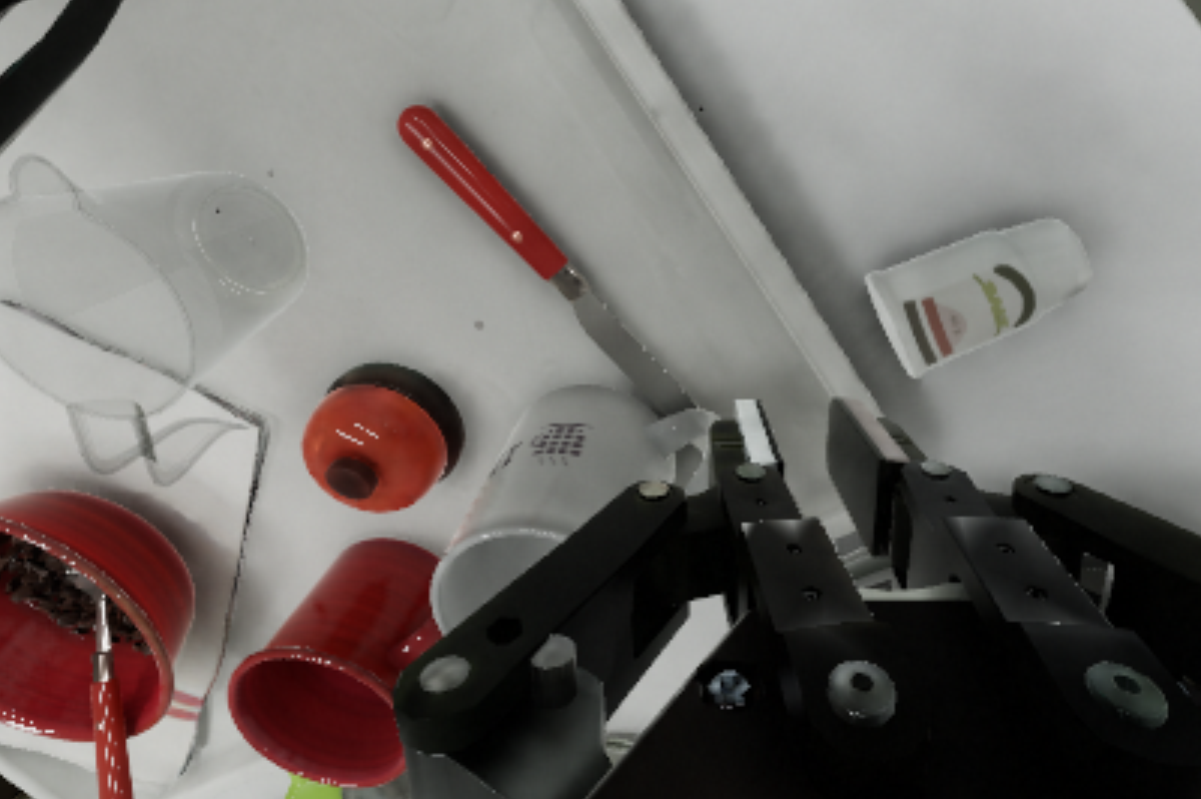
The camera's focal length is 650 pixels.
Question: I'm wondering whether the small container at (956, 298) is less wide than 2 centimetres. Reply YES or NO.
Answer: NO.

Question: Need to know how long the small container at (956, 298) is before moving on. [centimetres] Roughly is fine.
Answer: 7 centimetres.

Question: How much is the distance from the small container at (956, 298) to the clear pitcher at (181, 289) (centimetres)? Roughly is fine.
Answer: 26 centimetres.

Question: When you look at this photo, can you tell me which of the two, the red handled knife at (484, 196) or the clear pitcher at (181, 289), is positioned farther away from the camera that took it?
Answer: The red handled knife.

